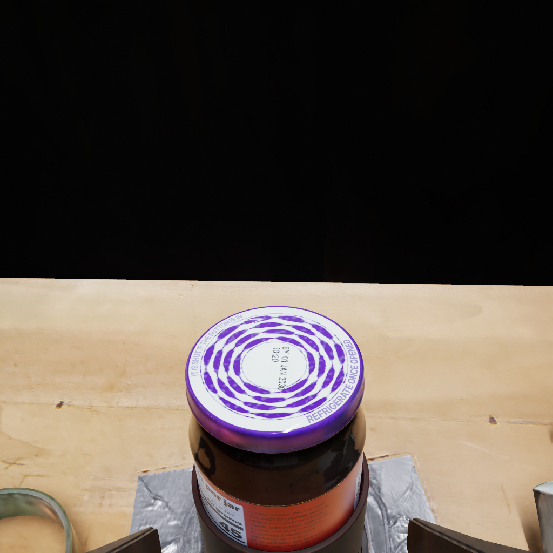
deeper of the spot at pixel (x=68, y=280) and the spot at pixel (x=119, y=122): The spot at pixel (x=119, y=122)
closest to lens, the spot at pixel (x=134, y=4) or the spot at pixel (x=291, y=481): The spot at pixel (x=291, y=481)
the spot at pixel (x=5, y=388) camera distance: 14.1in
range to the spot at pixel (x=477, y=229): 27.6in
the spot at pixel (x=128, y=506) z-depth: 11.1in
